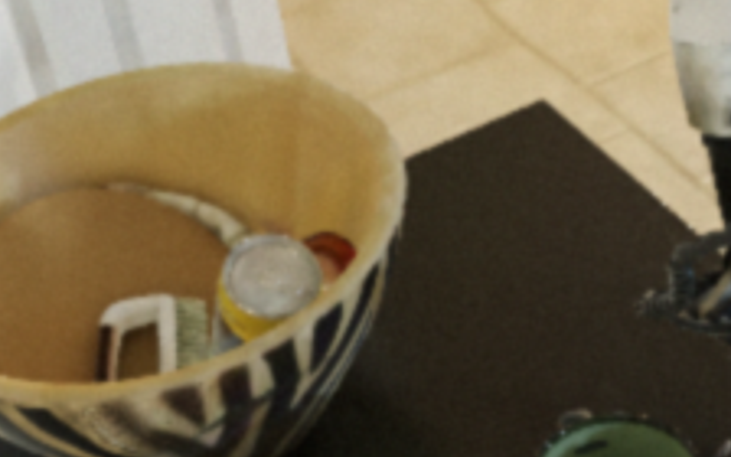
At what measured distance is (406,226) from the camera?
1.286 meters

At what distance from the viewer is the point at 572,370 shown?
1.144 meters

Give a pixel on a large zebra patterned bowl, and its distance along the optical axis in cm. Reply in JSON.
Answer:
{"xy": [226, 115], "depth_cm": 119.9}

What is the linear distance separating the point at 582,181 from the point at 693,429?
0.262m

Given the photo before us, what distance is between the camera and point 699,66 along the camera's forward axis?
85.9 centimetres

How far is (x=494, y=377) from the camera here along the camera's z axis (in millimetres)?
1152

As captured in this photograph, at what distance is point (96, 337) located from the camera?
3.695 ft

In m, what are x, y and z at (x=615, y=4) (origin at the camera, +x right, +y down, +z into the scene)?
(0.388, -0.349, 2.855)

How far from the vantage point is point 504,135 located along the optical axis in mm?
1352

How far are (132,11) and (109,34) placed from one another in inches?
1.64

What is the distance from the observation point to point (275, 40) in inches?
90.44

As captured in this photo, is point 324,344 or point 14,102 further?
point 14,102

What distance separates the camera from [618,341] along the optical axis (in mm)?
1158

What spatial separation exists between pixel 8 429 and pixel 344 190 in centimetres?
25.8

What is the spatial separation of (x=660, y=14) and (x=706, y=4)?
6.569ft

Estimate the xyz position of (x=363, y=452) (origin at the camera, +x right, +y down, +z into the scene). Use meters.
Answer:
(-0.001, 0.135, 1.120)
